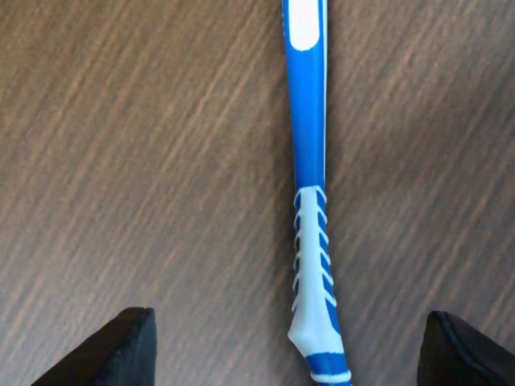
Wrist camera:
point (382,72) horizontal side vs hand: right
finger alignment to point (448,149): right 4.1 cm / up 0.7 cm
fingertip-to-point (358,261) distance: 5.4 cm
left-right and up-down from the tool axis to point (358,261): right 2.0 cm / down 1.7 cm
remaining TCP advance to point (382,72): 7.0 cm
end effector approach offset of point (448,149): 5.8 cm
